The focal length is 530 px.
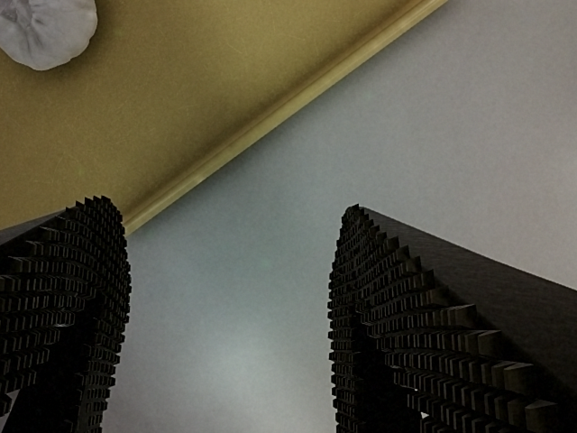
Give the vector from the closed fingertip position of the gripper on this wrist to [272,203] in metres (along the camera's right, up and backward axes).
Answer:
(0.000, 0.009, -0.134)

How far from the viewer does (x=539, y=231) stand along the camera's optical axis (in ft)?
0.63

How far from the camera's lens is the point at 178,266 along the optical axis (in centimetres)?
22.6

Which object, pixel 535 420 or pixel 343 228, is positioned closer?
pixel 535 420

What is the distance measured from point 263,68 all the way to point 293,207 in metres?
0.06

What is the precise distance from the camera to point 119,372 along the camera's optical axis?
241 millimetres

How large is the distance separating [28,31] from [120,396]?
0.534 feet

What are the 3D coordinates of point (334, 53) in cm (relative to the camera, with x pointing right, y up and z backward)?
(1.7, 6.0, -19.5)

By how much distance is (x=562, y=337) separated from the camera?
2.8 cm

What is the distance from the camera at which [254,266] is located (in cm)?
21.9

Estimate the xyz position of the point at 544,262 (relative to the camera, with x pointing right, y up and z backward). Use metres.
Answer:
(0.092, -0.016, -0.194)

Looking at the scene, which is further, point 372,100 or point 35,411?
point 372,100

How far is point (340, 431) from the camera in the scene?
0.220 ft

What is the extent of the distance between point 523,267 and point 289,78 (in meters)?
0.11

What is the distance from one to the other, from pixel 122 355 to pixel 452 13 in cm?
19.8

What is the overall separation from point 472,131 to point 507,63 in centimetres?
2.5

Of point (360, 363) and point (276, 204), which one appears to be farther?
point (276, 204)

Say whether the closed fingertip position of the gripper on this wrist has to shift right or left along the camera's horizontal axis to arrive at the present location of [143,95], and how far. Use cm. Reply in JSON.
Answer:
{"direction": "left", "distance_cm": 5.3}

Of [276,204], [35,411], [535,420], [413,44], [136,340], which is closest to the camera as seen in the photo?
[535,420]

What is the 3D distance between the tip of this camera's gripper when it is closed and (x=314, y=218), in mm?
132

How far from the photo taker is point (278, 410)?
0.744 feet

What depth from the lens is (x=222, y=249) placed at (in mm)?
220

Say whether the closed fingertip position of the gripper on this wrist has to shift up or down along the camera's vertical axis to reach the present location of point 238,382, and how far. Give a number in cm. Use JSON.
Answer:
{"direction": "down", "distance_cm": 6.8}

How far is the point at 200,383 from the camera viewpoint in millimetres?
233

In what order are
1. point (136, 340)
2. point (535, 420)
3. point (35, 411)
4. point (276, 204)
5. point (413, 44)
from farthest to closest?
point (136, 340)
point (276, 204)
point (413, 44)
point (35, 411)
point (535, 420)

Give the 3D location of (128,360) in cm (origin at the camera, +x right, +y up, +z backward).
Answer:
(-7.4, -6.6, -23.9)

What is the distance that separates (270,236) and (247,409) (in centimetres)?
7.8
